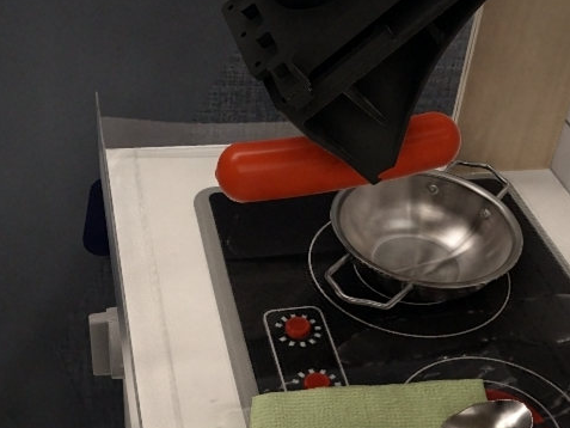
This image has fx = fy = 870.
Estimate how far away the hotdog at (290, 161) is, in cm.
37.7
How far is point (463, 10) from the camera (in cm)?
32.0
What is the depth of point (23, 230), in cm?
63.0
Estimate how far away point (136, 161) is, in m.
0.510
